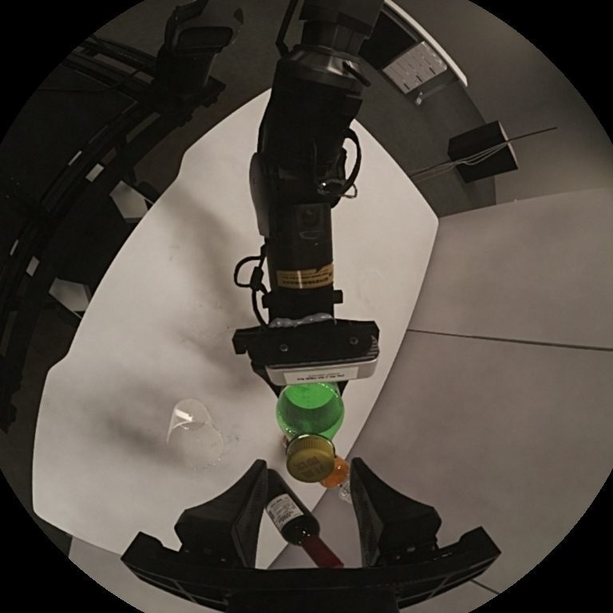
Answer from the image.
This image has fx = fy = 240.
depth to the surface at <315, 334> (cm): 15
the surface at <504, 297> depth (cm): 37
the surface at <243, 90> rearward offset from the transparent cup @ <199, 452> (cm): 78
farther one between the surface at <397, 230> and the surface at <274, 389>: surface at <397, 230>
